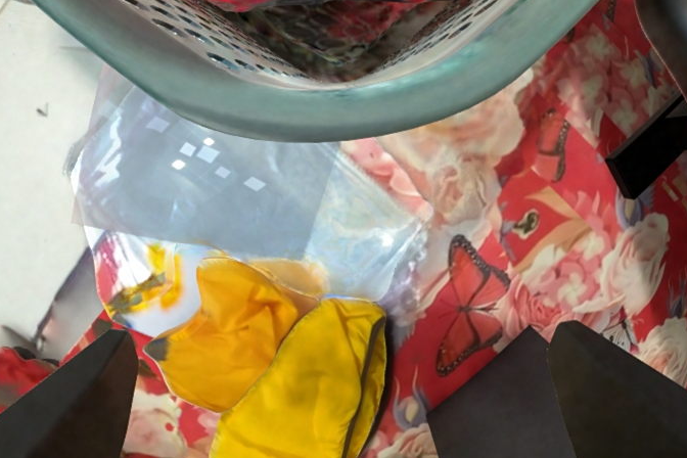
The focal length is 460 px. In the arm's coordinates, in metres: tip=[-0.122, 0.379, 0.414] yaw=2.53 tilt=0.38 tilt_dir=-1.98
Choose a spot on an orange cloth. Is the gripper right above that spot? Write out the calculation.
Orange cloth: at (249, 304)
Where the gripper would land: (343, 198)
Gap right in the image ≈ -0.077 m
Gap up in the image ≈ -0.084 m
Image right, in the arm's axes = (cos(yaw), sin(yaw)) = (cos(2.53), sin(2.53)) = (-0.819, 0.574)
Image up, in the arm's axes = (-sin(yaw), cos(yaw)) = (-0.574, -0.819)
Move = gap right × image right + gap up × image up = -0.077 × (-0.819, 0.574) + (-0.084) × (-0.574, -0.819) = (0.111, 0.025) m
New position = tip + move = (-0.122, 0.379) + (0.111, 0.025) = (-0.011, 0.404) m
Distance to move = √(0.111² + 0.025²) = 0.114 m
Lined up (within 0.02 m)? 0.114 ≥ 0.02, so no
